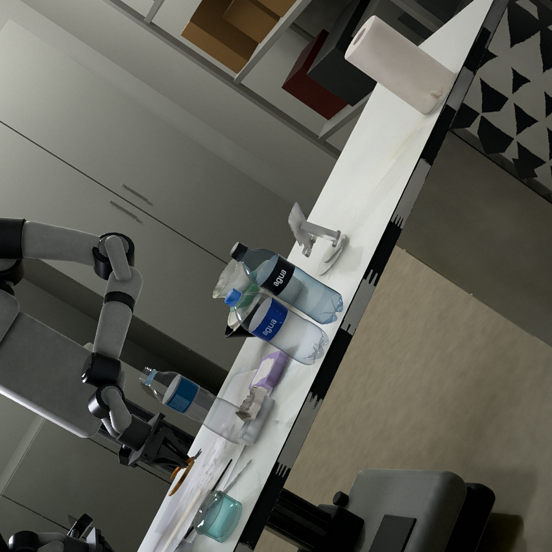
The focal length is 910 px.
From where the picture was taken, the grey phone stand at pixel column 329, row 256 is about 1.84 m away.
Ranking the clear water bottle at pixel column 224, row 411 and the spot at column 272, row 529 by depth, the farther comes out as the spot at column 272, row 529.
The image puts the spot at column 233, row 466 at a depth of 1.67 m.
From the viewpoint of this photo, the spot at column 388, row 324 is 3.47 m away.
